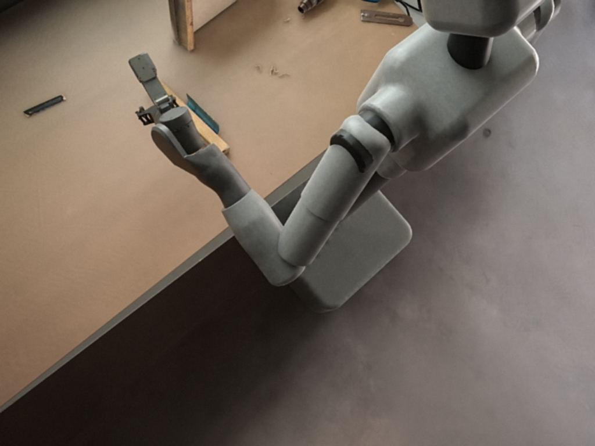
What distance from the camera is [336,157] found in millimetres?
814

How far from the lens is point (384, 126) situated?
2.621ft

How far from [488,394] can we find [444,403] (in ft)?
0.666

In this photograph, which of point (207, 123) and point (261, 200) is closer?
point (261, 200)

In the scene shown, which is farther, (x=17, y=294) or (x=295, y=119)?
(x=295, y=119)

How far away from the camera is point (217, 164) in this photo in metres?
0.904

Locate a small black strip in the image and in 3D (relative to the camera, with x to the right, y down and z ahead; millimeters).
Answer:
[52,101], at (-611, -303, 1229)

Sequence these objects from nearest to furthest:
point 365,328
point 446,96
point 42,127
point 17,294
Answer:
1. point 446,96
2. point 17,294
3. point 42,127
4. point 365,328

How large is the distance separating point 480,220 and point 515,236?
0.183 meters

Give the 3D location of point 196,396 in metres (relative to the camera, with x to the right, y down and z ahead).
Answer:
(-0.381, 0.656, 1.865)

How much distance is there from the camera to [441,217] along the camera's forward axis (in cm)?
222.0

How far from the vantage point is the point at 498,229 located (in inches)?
88.85

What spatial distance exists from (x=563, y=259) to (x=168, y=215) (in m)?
1.889

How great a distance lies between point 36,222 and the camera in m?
1.159

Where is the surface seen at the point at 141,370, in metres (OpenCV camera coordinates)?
(-0.586, 0.556, 1.852)

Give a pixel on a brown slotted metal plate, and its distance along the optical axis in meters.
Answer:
(366, 14), 1.455 meters

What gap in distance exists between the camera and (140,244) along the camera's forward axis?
1.189 meters

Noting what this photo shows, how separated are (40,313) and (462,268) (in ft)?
5.544

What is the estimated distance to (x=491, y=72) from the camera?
821 mm
